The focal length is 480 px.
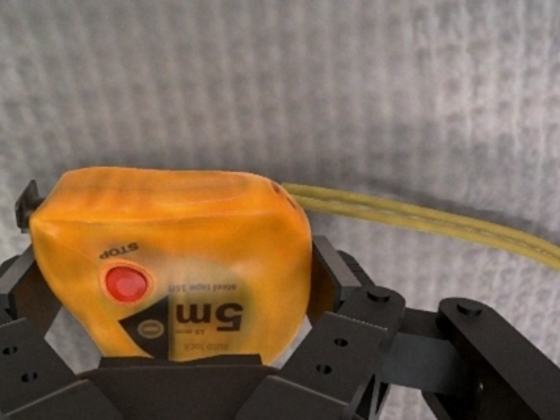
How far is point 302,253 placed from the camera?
130mm

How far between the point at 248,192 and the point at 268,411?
2.80 inches

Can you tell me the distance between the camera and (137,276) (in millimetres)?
118

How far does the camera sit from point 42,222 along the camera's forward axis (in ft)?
0.366

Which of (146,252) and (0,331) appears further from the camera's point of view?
(146,252)

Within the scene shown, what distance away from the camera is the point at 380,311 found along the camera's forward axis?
0.110 metres

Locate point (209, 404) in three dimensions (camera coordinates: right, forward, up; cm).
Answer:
(-1.2, 7.7, -3.2)

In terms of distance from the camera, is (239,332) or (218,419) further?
(239,332)

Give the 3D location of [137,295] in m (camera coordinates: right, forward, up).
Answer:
(-0.038, 0.121, -0.023)

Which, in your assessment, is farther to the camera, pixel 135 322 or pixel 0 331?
pixel 135 322

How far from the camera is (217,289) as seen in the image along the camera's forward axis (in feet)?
0.412

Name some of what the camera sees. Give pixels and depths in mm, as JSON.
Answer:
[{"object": "orange tape measure", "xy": [252, 234], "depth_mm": 123}]

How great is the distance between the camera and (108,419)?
61 millimetres

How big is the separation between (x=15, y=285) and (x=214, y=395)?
2.44 inches

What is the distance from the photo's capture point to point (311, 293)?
144 millimetres

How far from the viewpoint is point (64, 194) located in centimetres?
12.1

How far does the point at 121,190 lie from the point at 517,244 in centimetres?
12.8

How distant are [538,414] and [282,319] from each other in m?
0.068
